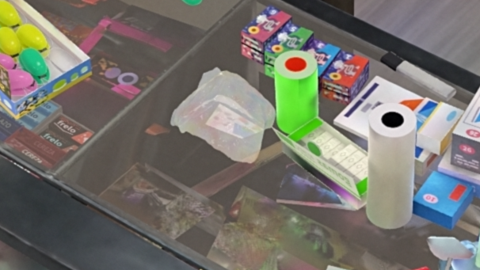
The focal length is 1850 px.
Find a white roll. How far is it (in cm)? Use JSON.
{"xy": [386, 140], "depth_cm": 215.6}
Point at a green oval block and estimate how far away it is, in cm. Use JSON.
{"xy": [37, 69], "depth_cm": 246.2}
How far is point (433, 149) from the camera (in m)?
2.307
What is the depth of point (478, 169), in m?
2.269
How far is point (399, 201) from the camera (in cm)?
222.5
